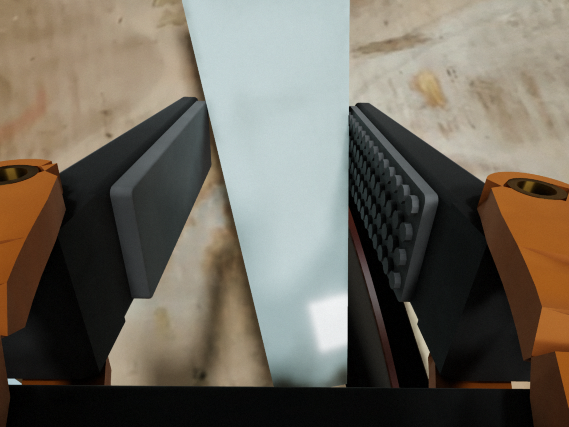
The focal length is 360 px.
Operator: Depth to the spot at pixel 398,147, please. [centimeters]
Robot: 7.0
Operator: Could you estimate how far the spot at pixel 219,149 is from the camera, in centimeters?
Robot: 9.9
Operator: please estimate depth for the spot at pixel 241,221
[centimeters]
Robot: 9.5
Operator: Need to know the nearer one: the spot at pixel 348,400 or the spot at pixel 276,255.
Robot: spot at pixel 348,400
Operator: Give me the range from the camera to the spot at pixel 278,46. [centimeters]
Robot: 10.6
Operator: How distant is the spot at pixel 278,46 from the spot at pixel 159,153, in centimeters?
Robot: 6.2
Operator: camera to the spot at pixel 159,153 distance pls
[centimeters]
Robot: 6.3
